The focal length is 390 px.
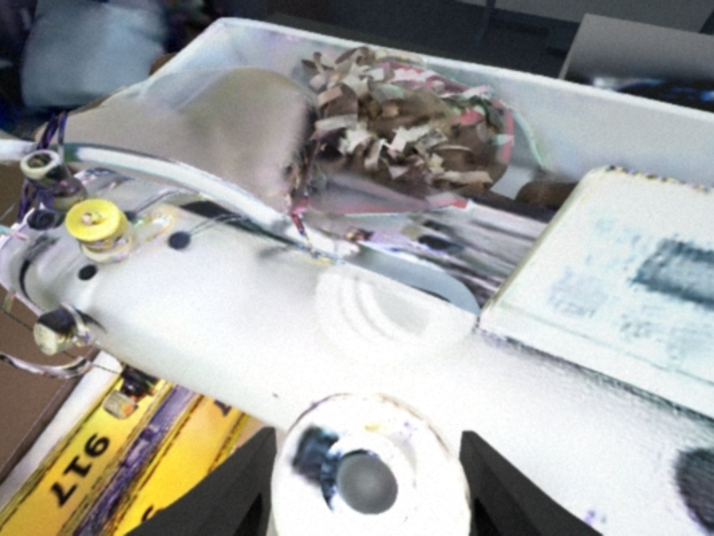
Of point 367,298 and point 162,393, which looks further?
point 162,393

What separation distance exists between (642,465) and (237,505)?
13.3 cm

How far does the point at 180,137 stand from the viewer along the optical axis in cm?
51.3

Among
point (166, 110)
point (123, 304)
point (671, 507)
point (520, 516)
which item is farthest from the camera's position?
point (166, 110)

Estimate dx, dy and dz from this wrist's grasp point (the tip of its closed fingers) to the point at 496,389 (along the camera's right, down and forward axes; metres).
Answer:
(0.049, -0.001, 0.044)

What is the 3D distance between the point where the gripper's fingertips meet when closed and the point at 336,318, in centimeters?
6.5

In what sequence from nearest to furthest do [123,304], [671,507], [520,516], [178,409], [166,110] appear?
[520,516] < [671,507] < [123,304] < [178,409] < [166,110]

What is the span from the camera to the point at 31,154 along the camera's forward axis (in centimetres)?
18.1

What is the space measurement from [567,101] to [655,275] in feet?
1.985

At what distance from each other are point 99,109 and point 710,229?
2.255 ft

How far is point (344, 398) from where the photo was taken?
0.089 metres

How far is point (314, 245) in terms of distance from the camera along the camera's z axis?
17.1cm

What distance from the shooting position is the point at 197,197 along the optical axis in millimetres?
205

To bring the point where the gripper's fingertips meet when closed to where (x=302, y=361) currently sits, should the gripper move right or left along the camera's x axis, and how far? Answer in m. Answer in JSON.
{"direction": "left", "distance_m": 0.024}

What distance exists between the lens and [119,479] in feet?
1.024

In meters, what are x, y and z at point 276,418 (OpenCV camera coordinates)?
(-0.033, 0.062, 0.159)

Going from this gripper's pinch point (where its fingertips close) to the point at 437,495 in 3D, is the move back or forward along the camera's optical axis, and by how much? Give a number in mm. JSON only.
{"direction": "back", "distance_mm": 25}

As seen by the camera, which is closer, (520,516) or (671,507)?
(520,516)

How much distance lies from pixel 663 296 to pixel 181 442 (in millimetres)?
345

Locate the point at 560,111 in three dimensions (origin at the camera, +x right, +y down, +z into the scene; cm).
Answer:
(33.5, -25.7, 63.5)

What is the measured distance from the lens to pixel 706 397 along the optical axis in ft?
0.438

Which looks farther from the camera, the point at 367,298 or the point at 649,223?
the point at 367,298

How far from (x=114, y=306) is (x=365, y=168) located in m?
0.319

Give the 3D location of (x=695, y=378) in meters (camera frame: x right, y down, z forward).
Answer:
(0.118, 0.038, 0.133)

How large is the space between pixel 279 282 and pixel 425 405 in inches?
3.09

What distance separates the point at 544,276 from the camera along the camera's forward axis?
0.142 meters

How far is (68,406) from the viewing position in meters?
0.344
